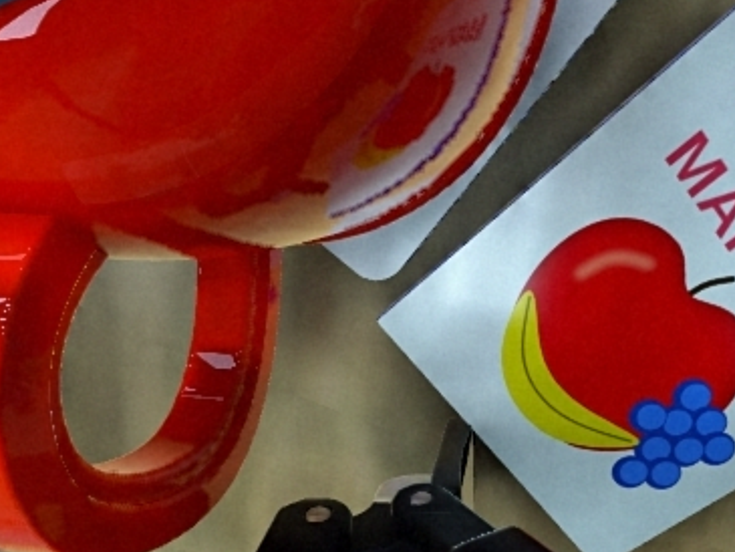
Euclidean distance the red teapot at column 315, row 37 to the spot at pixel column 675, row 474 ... 12.8 cm
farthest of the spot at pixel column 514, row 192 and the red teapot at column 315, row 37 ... the spot at pixel column 514, row 192
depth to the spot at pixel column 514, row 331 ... 13.2 cm
